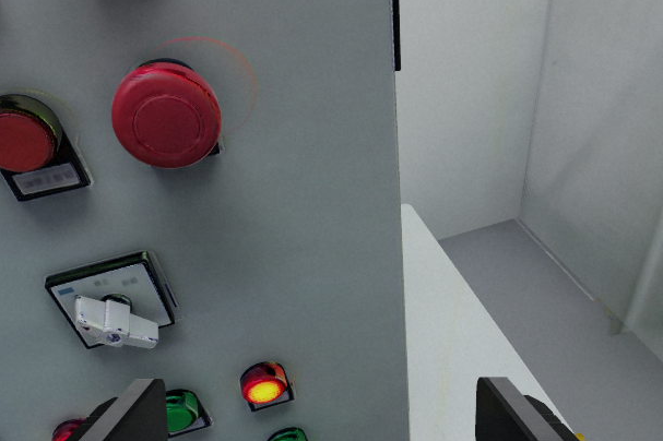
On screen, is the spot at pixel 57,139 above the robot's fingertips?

yes

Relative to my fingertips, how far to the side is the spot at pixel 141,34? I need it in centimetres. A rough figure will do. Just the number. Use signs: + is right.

-7

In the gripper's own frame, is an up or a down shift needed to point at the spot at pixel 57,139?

up

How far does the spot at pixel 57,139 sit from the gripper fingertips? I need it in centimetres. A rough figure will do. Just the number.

15

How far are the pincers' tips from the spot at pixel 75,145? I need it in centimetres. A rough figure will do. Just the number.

16

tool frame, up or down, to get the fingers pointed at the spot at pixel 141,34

up

